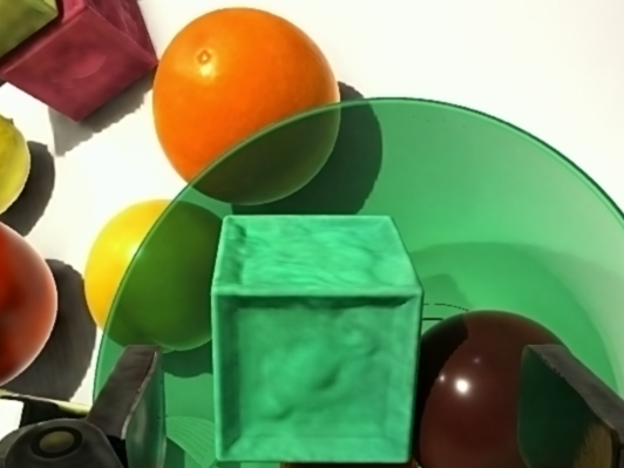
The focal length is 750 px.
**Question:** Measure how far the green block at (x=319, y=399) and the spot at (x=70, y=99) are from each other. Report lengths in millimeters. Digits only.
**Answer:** 225

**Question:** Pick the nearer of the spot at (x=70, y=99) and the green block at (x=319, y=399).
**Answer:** green block at (x=319, y=399)

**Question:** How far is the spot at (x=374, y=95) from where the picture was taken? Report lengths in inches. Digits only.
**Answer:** 11.9

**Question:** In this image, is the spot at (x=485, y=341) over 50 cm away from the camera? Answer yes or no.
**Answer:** no

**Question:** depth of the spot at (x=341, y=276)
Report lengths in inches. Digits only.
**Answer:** 7.9

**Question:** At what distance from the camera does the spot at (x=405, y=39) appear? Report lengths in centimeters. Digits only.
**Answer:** 30.3

